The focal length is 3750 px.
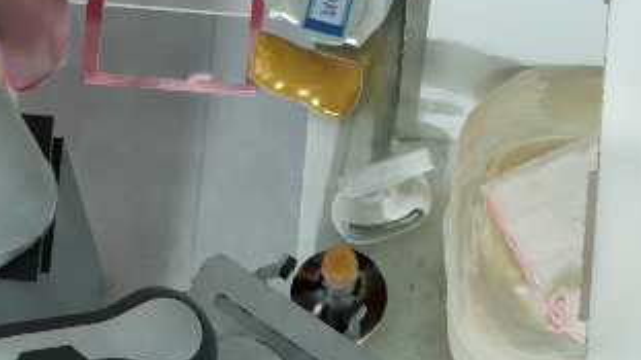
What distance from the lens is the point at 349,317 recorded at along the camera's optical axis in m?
3.516

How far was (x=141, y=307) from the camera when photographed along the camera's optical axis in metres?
3.305

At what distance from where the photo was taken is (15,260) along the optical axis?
3.749m

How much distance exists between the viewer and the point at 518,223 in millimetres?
3374

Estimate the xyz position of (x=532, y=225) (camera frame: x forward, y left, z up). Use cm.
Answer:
(337.3, -19.1, -4.1)

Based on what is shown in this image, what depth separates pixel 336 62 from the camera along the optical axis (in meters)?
3.786

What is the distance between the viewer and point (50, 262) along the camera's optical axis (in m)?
3.776

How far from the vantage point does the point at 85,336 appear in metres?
3.283

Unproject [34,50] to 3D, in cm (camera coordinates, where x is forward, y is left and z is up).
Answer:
(426.4, 32.5, 14.7)

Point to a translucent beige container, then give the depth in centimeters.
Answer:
(505, 317), 339.7 centimeters

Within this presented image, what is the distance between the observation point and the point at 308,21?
12.413ft
